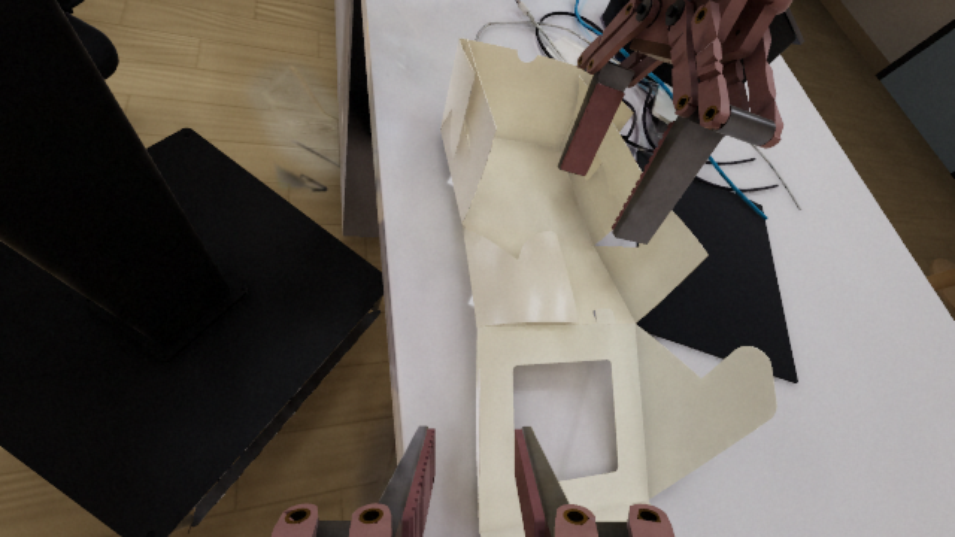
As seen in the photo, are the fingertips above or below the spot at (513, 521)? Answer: The fingertips appear above the spot at (513, 521) in the photo.
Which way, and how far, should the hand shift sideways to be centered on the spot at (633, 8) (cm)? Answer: The left-right offset of the spot at (633, 8) with respect to the end effector is 8.3 cm right.
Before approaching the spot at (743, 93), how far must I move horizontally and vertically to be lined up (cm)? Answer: Lining the jaws up with the spot at (743, 93) requires a translation of 11.5 cm right and 15.1 cm up.
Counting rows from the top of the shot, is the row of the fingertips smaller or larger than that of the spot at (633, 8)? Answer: The row number is larger for the fingertips.
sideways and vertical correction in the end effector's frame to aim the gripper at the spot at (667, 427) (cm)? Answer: The in-plane displacement from the gripper axis to the spot at (667, 427) amounts to 13.3 cm right and 3.8 cm down.
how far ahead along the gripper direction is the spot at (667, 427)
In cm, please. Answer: The approach-axis offset between the TCP and the spot at (667, 427) is 10.9 cm.
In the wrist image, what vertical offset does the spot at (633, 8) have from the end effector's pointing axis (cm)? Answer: In end-effector coordinates, the vertical delta from the gripper's pointing axis to the spot at (633, 8) is 21.2 cm up.
